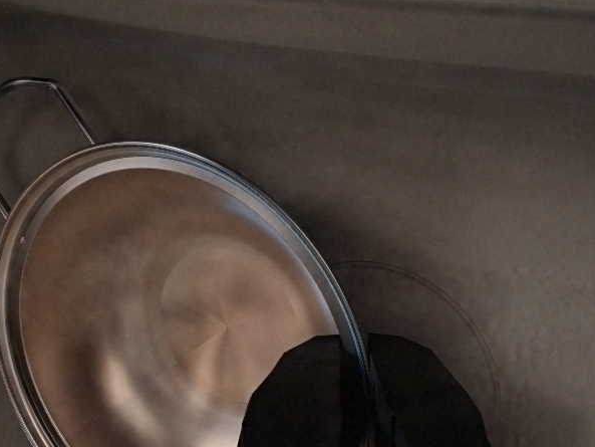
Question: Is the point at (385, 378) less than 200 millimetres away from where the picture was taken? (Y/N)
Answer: Y

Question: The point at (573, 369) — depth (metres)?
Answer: Around 0.146 metres

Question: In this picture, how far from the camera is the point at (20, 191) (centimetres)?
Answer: Around 19.8 centimetres

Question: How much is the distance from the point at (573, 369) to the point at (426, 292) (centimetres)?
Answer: Around 3.3 centimetres

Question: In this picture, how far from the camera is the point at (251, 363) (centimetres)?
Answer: Around 17.9 centimetres

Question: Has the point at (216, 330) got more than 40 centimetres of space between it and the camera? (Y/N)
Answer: N

